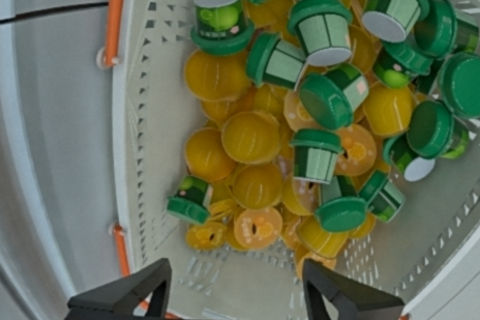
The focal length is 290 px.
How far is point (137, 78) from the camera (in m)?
0.207
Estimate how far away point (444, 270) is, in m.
0.219
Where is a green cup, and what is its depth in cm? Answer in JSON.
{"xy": [470, 91], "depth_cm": 17.3}
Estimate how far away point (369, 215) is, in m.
0.341
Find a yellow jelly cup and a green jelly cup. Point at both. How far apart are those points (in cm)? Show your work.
Yellow jelly cup: at (250, 195), depth ≈ 33.5 cm
Green jelly cup: at (319, 151), depth ≈ 26.9 cm
Gap across the image ≈ 7.6 cm
Depth gap = 33.5 - 26.9 = 6.6 cm
Distance = √(gap across the image² + depth gap²) = √(7.6² + 6.6²) = 10.1 cm
